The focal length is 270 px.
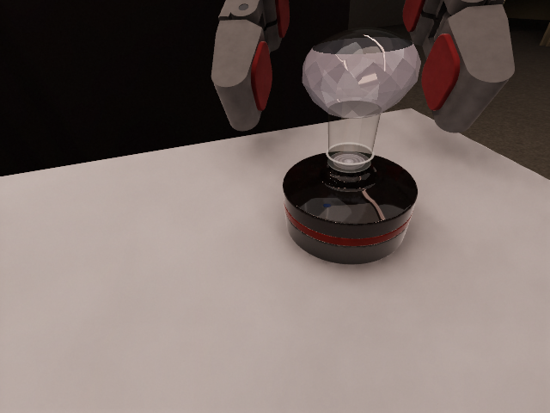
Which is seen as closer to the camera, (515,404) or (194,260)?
(515,404)

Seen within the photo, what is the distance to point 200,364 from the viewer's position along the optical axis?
0.263ft

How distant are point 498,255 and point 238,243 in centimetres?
10.2

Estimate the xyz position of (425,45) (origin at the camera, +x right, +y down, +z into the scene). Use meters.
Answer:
(0.095, -0.102, 0.170)

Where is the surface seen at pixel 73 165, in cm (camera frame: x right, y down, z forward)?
(-14.4, -2.9, 19.2)

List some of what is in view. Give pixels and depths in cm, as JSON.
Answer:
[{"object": "black round stamp", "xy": [356, 207], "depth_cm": 9.4}, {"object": "short round black cylinder", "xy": [337, 255], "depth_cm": 10.1}]

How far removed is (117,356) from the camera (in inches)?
3.30

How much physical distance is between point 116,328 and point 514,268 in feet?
0.464

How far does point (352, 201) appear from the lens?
95 millimetres

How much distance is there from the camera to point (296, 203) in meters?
0.101

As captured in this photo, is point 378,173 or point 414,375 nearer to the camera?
point 414,375

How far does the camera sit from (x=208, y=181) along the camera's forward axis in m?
0.161

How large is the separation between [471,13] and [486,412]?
0.542 feet

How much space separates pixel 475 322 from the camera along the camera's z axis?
3.28 inches

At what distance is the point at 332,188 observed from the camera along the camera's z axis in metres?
0.101

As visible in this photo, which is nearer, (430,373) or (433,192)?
(430,373)

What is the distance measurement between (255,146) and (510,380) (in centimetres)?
16.8

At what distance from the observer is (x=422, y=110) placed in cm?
178.5
